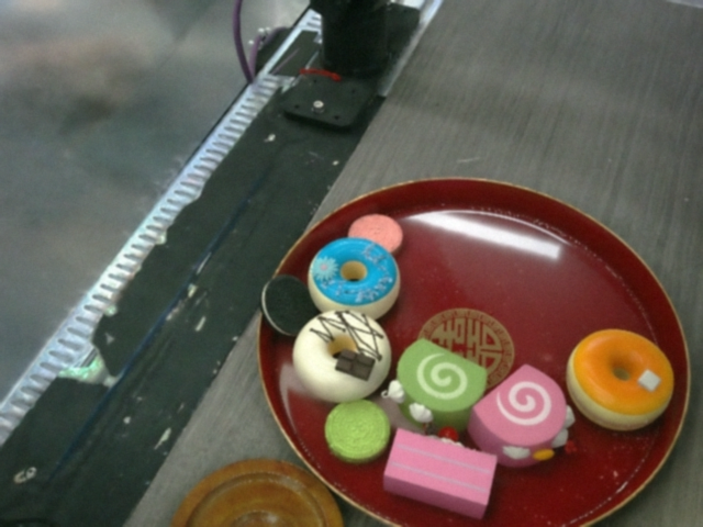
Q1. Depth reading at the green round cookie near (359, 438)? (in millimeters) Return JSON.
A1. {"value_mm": 511}

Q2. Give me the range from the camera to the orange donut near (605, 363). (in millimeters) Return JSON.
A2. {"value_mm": 516}

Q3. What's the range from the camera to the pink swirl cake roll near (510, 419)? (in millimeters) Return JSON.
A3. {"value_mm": 491}

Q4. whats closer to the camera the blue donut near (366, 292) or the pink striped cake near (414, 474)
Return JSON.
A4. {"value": "pink striped cake"}

